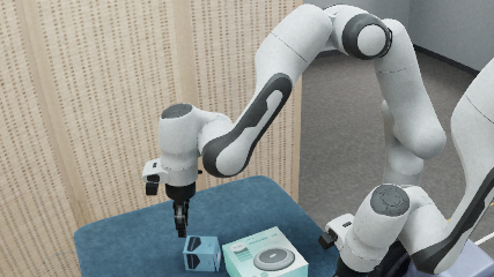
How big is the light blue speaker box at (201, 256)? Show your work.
Physical span ≈ 9.5 cm
Edges: (201, 236), (201, 271)
Span in pixels = 271 − 236 = 35 px
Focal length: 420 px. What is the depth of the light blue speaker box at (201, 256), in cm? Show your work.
Distance from the camera = focal length × physical span ÷ span in pixels = 420 × 9.5 ÷ 35 = 114.0 cm
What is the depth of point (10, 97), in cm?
117.9
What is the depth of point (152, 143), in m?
1.648
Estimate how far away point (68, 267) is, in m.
1.621
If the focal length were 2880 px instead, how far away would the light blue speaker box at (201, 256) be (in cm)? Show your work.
Distance from the camera = focal length × physical span ÷ span in pixels = 2880 × 9.5 ÷ 35 = 781.7 cm
